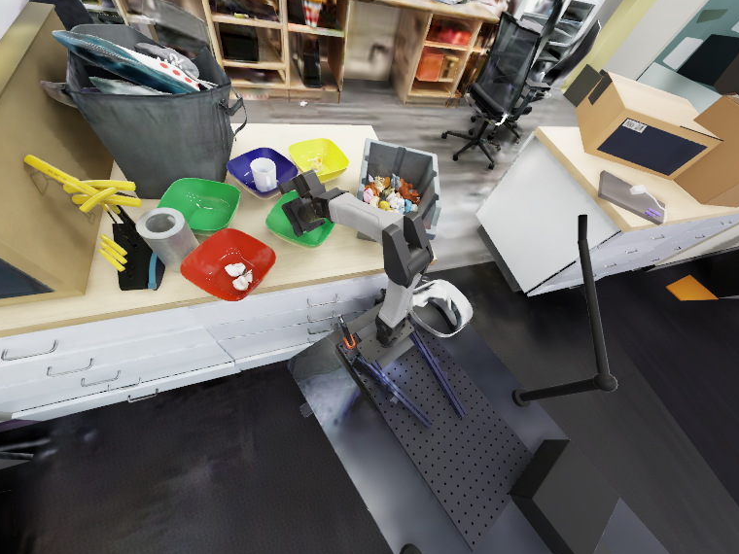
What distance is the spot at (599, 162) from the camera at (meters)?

1.581 m

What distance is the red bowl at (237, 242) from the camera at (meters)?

0.793 m

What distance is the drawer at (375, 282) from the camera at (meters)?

0.965 m

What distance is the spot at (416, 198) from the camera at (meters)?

1.027 m

